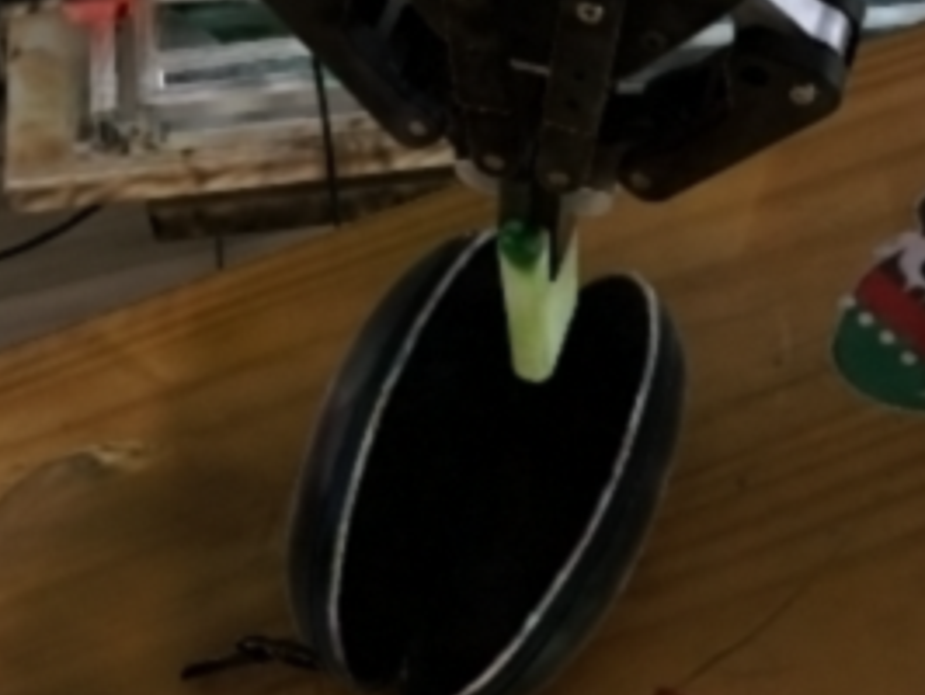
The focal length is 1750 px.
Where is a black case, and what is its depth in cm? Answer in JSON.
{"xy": [439, 575], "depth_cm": 54.7}
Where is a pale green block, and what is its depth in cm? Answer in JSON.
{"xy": [547, 328], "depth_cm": 45.0}
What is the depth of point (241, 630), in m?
0.554
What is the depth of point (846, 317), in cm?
58.9
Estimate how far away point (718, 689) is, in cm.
53.1
